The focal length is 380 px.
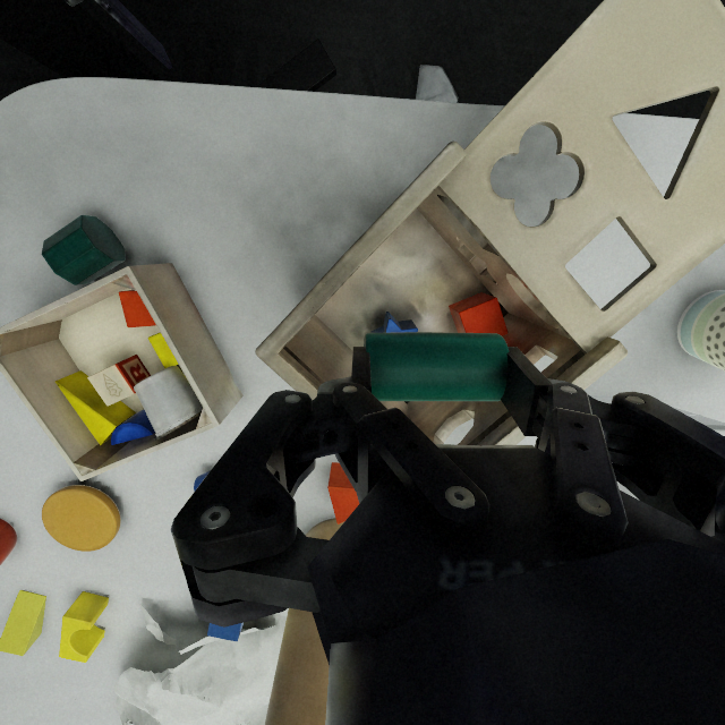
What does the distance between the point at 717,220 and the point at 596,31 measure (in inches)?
4.20

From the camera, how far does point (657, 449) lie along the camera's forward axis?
4.53 inches

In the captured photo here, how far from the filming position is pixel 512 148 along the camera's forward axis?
17.7 centimetres

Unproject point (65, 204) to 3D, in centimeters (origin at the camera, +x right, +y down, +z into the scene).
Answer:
(-24.4, -13.0, 30.8)

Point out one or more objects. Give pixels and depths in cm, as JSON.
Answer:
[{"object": "yellow arch block", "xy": [77, 621], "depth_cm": 39.1}, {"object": "green cylinder", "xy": [457, 361], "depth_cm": 15.6}, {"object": "small white container", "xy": [179, 408], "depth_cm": 29.8}, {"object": "dark green block", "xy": [77, 247], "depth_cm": 28.0}, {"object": "toy block", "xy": [134, 372], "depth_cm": 32.6}]

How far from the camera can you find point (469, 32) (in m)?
0.85

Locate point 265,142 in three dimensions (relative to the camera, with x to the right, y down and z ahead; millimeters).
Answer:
(-76, -173, 295)

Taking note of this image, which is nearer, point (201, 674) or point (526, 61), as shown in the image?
point (201, 674)

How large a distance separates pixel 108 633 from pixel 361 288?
1.626 feet

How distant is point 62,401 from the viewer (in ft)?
1.04

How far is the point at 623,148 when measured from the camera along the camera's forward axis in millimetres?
177

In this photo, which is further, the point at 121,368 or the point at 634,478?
the point at 121,368

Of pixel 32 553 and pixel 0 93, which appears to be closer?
pixel 32 553

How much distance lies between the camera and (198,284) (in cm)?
32.6

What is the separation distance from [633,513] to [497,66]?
43.03 inches

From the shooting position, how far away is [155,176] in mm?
302

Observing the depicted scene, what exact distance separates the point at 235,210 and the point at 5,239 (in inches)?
7.78

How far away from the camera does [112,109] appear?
0.949ft
